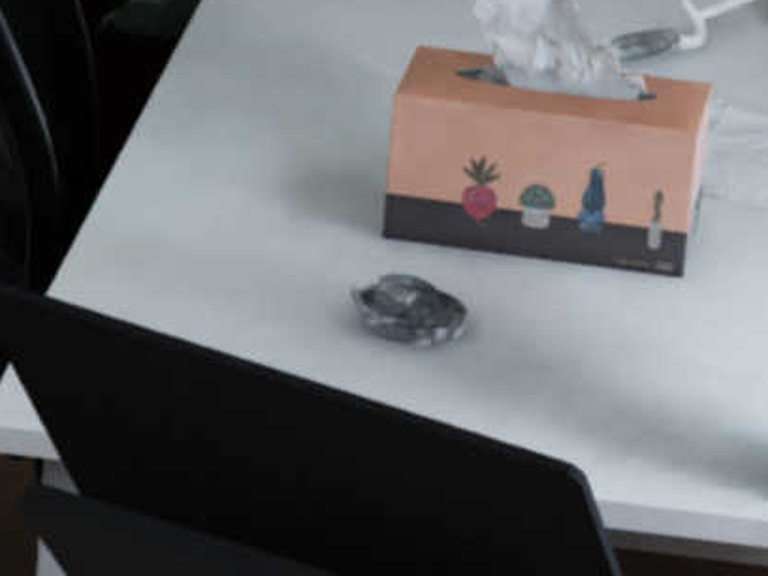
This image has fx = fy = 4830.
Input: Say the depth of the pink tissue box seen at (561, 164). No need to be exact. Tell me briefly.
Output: Maybe 12 ft.
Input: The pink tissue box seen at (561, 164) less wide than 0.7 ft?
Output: yes
